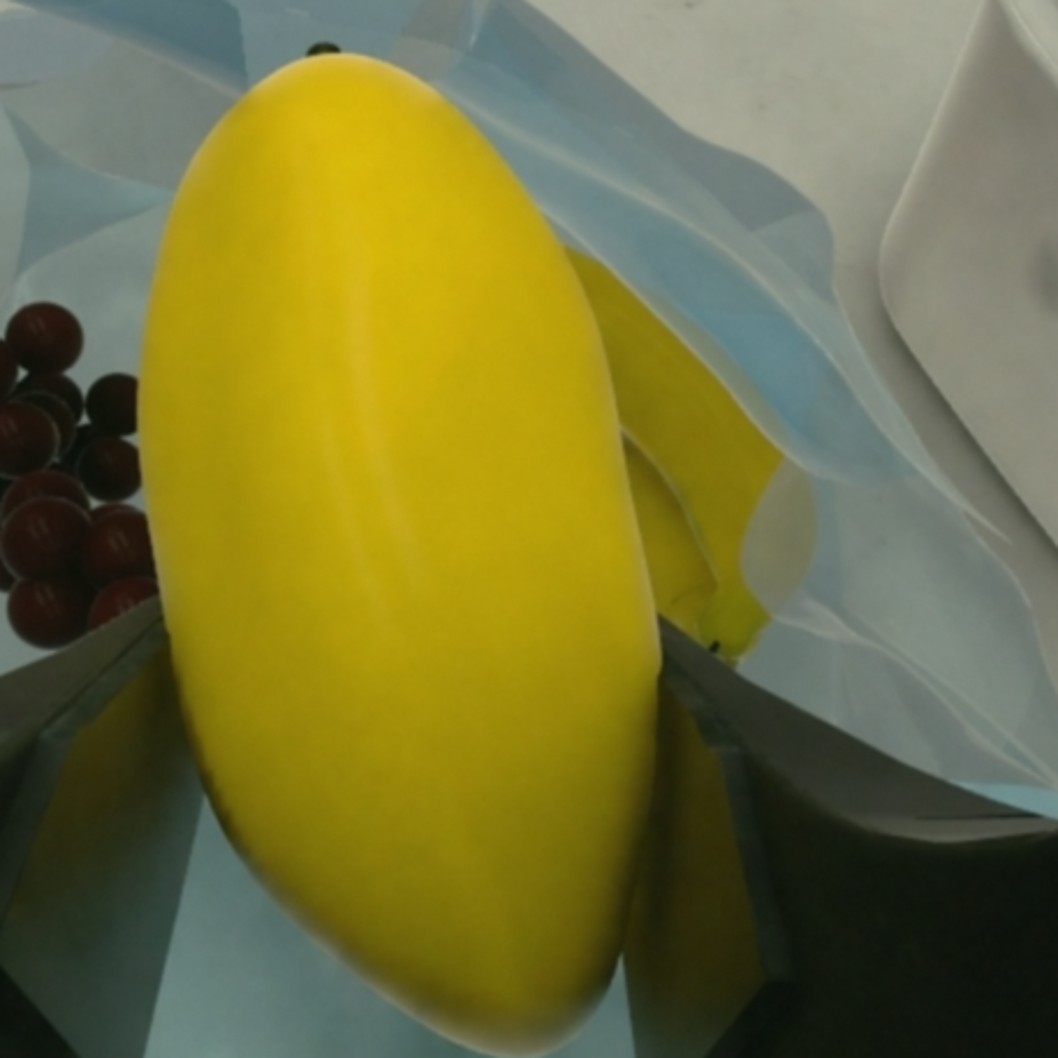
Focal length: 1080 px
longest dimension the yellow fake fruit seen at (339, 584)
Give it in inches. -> I'd say 4.3 in.
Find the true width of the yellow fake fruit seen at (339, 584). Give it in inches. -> About 2.0 in, judging by the image.
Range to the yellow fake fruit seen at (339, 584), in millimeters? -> Approximately 97 mm.
